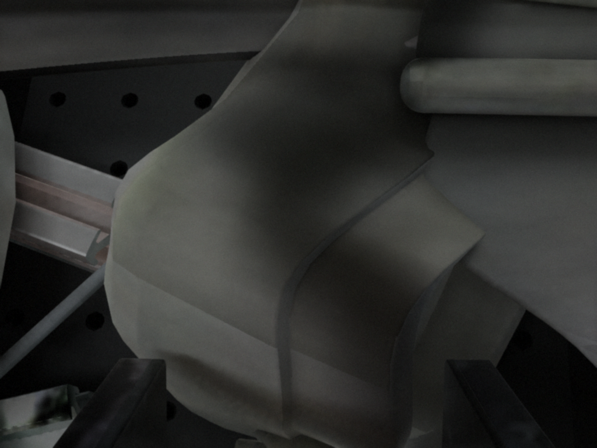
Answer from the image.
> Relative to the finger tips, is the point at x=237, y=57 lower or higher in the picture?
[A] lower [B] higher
B
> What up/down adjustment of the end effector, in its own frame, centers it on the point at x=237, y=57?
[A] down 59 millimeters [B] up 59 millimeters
B
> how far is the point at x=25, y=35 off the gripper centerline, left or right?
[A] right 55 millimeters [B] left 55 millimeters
B
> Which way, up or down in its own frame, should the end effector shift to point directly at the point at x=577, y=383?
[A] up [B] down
B
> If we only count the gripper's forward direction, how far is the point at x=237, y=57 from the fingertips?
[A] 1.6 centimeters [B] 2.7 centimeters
B
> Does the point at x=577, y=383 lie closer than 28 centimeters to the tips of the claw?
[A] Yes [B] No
A
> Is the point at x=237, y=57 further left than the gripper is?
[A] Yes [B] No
A
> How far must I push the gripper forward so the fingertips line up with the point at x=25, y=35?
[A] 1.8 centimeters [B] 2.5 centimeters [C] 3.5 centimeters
C
